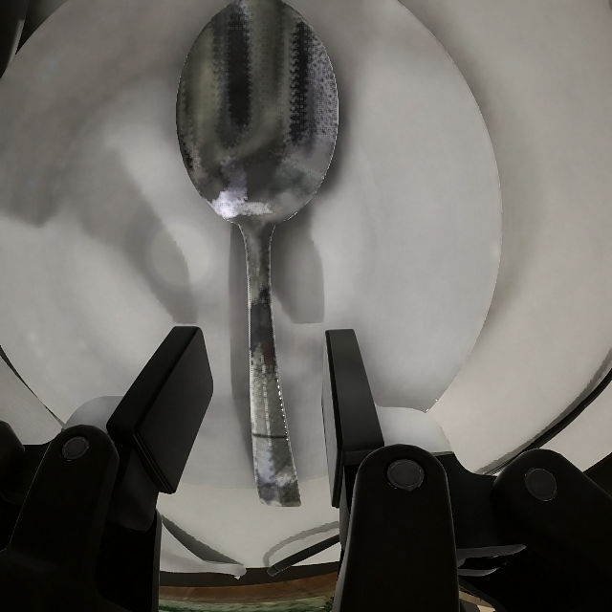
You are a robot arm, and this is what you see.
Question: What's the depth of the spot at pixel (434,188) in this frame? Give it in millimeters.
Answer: 64mm or so.

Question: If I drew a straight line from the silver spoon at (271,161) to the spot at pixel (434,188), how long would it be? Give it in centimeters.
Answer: I get 3.9cm.

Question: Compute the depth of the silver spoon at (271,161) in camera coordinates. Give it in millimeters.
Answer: That's 69mm.

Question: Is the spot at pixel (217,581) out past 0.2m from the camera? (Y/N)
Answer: Y.

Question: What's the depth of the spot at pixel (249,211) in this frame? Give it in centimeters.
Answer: It's 6.9cm away.

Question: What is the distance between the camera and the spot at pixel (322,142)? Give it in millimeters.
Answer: It's roughly 63mm from the lens.

